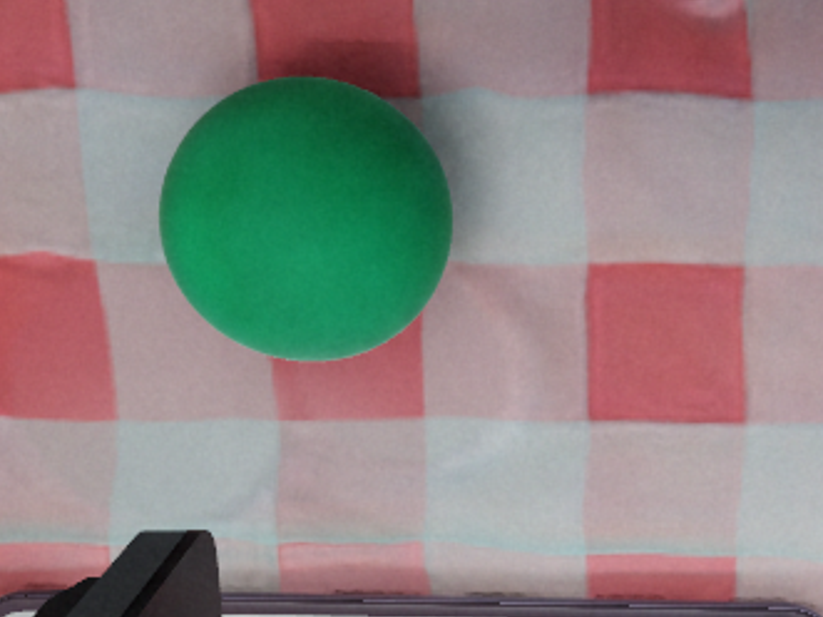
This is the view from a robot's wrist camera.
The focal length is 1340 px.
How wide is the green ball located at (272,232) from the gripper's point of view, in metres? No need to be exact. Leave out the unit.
0.06
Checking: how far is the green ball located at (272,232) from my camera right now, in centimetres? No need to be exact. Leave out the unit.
27
